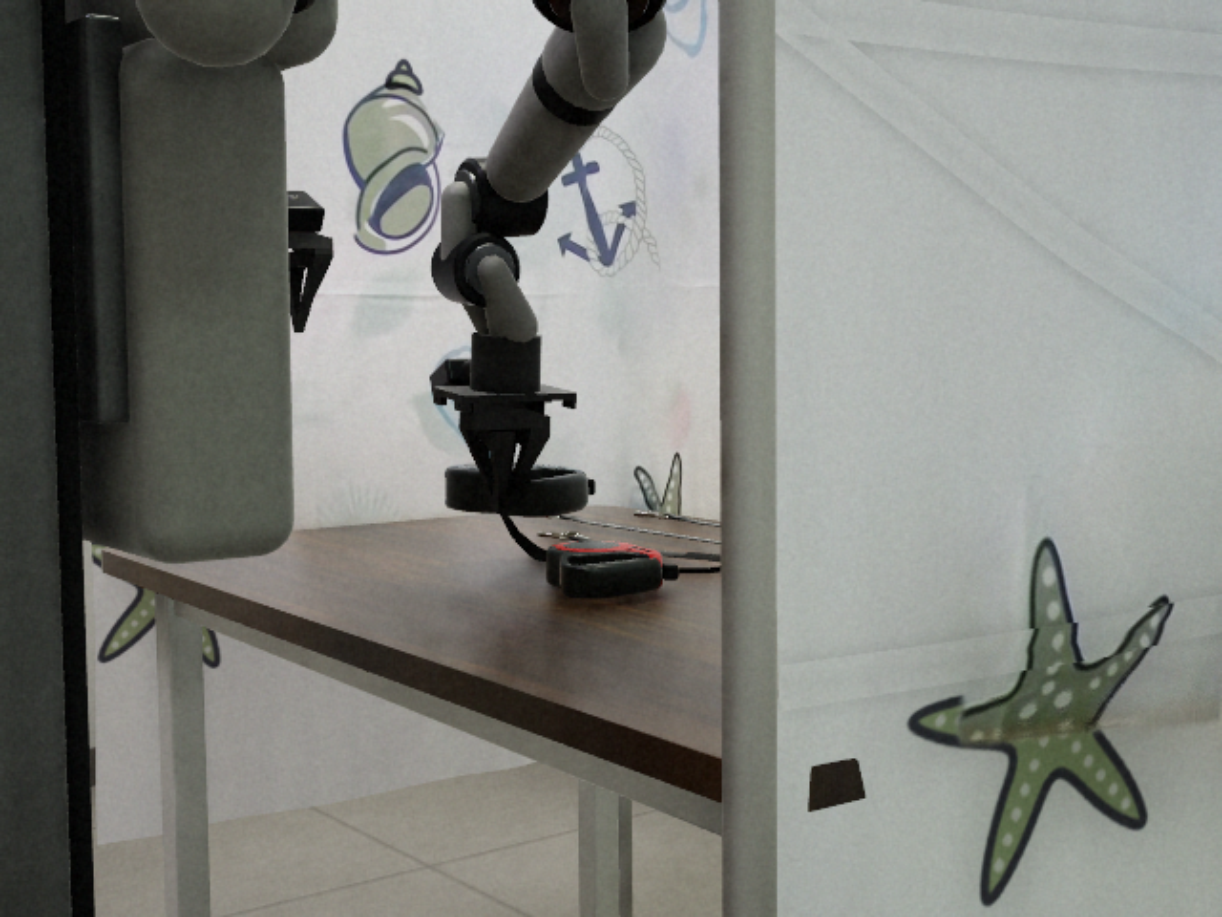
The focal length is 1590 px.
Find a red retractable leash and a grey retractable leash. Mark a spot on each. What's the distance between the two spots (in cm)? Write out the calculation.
Red retractable leash: pixel (623, 575), depth ≈ 119.3 cm
Grey retractable leash: pixel (560, 482), depth ≈ 128.7 cm
Offset in the image plane ≈ 8.5 cm
Depth offset = 128.7 − 119.3 = 9.4 cm
Distance = √(offset in the image plane² + depth offset²) = √(8.5² + 9.4²) = 12.7 cm
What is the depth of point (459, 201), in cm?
123.1
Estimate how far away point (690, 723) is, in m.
0.828
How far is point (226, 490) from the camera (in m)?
0.884
